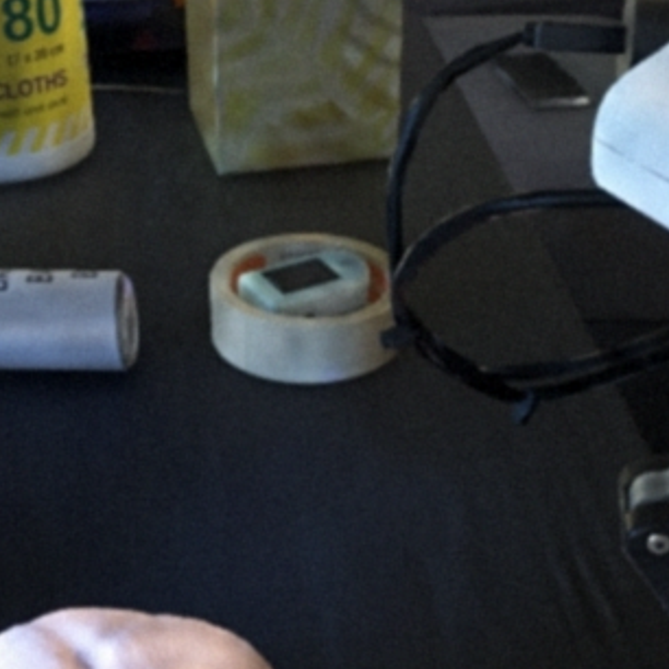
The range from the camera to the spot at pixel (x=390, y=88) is 89.4cm.
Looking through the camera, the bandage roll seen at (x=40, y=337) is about 68.4cm away.
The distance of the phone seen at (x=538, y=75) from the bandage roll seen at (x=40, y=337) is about 123.2cm.
